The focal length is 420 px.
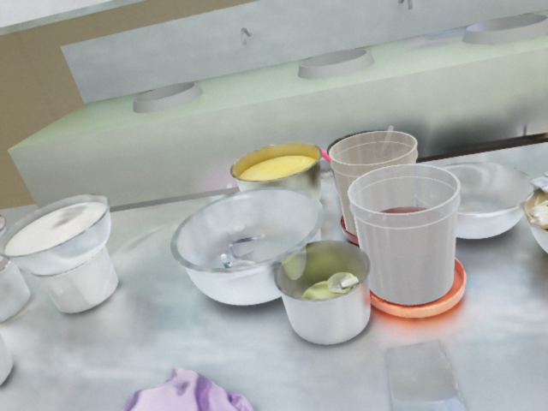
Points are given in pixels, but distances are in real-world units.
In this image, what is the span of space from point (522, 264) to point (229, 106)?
5.611 feet

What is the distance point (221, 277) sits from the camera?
597 millimetres

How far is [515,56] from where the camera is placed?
1877mm

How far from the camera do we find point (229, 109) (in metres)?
2.088

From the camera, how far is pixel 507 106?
198.3 cm

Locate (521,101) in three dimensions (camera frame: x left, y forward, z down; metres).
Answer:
(-1.150, 1.967, -0.483)

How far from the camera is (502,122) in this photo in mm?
2022

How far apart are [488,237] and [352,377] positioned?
0.341m

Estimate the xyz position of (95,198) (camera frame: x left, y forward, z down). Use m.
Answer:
(0.326, 0.775, -0.013)

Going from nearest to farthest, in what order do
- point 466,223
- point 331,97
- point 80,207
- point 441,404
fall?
point 441,404, point 466,223, point 80,207, point 331,97

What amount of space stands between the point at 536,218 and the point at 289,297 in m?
0.342

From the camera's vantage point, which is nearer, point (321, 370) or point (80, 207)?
point (321, 370)

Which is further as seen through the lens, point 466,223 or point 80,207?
point 80,207

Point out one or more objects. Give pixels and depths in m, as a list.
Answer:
- small steel pot (320, 319): 0.529 m
- orange lid (410, 312): 0.557 m
- white tub (98, 288): 0.727 m
- bowl (74, 241): 0.652 m

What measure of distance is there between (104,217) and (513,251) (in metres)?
0.645

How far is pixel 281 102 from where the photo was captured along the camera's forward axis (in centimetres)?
205.2

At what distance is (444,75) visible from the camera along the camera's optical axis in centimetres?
193.8

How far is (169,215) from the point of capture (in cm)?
99.2
